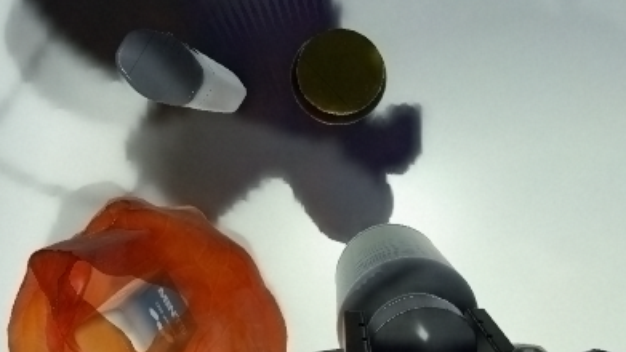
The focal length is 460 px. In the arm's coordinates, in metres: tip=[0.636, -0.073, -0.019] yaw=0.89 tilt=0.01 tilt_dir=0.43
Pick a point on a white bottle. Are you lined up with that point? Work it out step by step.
White bottle: pixel (401, 250)
Spot straight below the gripper: (397, 298)
Gap right in the picture ≈ -0.003 m
Gap up in the picture ≈ 0.026 m
Picture right, in the arm's axes = (cos(yaw), sin(yaw)) = (cos(0.89), sin(0.89)) = (0.629, 0.777)
Picture up, in the arm's axes = (-sin(yaw), cos(yaw)) = (-0.777, 0.629)
Move = gap right * picture right + gap up * picture up = -0.003 * (0.629, 0.777) + 0.026 * (-0.777, 0.629) = (-0.022, 0.014) m
Goal = tip + move = (0.636, -0.073) + (-0.022, 0.014) = (0.614, -0.059) m
Distance to move = sqrt((-0.022)^2 + 0.014^2) = 0.026 m
Lined up (within 0.02 m)? 0.026 >= 0.02, so no
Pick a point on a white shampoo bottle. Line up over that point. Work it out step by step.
White shampoo bottle: pixel (232, 96)
Spot straight below the gripper: (397, 298)
Gap right in the picture ≈ -0.088 m
Gap up in the picture ≈ 0.092 m
Picture right, in the arm's axes = (cos(yaw), sin(yaw)) = (cos(0.89), sin(0.89)) = (0.629, 0.777)
Picture up, in the arm's axes = (-sin(yaw), cos(yaw)) = (-0.777, 0.629)
Move = gap right * picture right + gap up * picture up = -0.088 * (0.629, 0.777) + 0.092 * (-0.777, 0.629) = (-0.127, -0.011) m
Goal = tip + move = (0.636, -0.073) + (-0.127, -0.011) = (0.509, -0.084) m
Distance to move = sqrt((-0.127)^2 + (-0.011)^2) = 0.127 m
Lined up before moving (within 0.02 m)? 0.127 >= 0.02, so no
